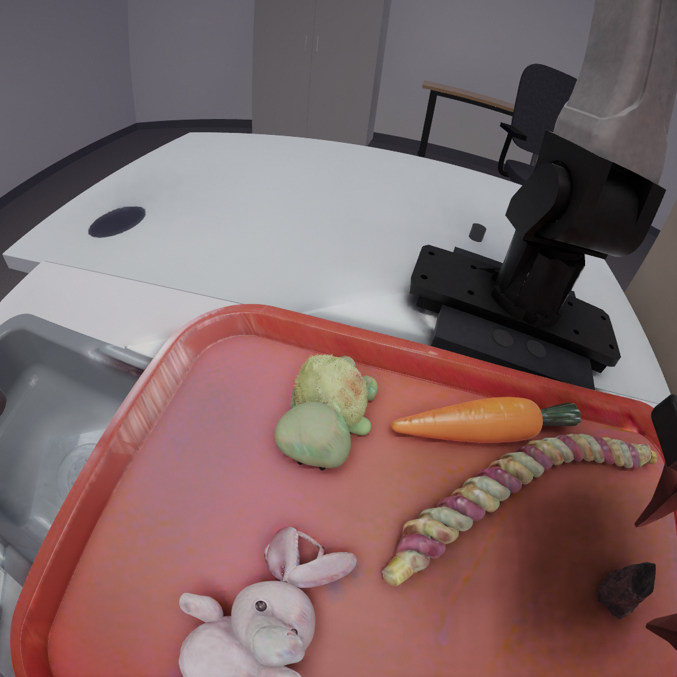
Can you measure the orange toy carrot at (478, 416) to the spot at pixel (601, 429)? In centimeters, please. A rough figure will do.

approximately 12cm

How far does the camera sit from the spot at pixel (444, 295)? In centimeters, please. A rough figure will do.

approximately 26cm

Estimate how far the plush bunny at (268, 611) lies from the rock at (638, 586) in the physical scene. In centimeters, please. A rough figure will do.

approximately 19cm

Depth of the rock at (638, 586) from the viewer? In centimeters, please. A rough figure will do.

approximately 10cm

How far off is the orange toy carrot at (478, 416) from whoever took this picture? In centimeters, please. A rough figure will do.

approximately 18cm

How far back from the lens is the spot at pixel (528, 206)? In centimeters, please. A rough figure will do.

approximately 20cm

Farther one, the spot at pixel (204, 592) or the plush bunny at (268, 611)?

the spot at pixel (204, 592)

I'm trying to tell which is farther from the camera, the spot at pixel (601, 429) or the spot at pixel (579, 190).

the spot at pixel (601, 429)

